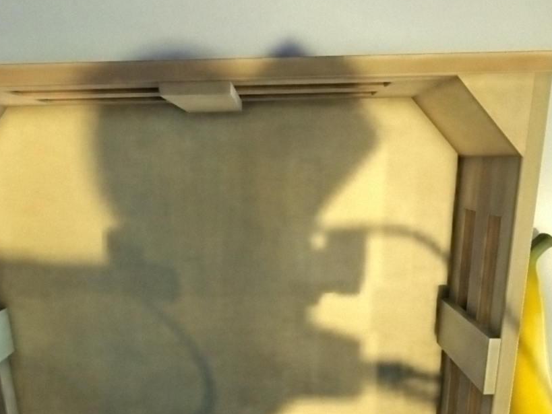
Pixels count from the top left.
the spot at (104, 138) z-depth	192 mm
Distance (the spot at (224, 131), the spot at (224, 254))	72 mm
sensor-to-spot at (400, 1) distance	189 mm
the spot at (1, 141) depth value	192 mm
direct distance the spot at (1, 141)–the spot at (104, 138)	59 mm
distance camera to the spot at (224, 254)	202 mm
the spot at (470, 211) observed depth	191 mm
